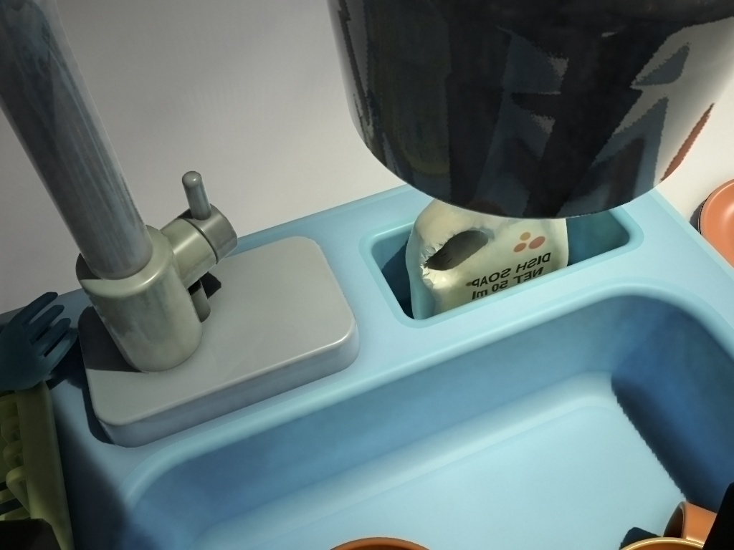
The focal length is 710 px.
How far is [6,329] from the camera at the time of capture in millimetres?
225

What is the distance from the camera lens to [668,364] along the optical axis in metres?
0.261

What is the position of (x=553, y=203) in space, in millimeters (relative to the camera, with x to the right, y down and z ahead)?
(13, -5, 50)

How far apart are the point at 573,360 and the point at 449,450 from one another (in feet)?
0.195

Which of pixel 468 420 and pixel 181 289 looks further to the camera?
pixel 468 420

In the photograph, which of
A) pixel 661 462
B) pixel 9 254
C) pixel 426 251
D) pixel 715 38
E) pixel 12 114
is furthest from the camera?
pixel 9 254

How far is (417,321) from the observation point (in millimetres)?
242

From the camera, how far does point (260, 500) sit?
0.827 ft

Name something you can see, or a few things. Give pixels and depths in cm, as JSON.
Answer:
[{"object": "blue toy fork", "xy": [16, 367], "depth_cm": 22.1}]

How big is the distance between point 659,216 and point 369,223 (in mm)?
109

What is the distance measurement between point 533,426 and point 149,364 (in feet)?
0.497

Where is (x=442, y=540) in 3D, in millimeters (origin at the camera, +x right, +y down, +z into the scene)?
(27, 96, 256)

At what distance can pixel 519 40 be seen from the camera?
0.124ft

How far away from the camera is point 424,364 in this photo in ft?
0.764

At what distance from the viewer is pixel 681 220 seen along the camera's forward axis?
10.47 inches

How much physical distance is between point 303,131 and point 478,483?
265mm

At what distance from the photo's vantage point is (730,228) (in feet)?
1.263

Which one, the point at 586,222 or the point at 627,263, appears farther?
the point at 586,222
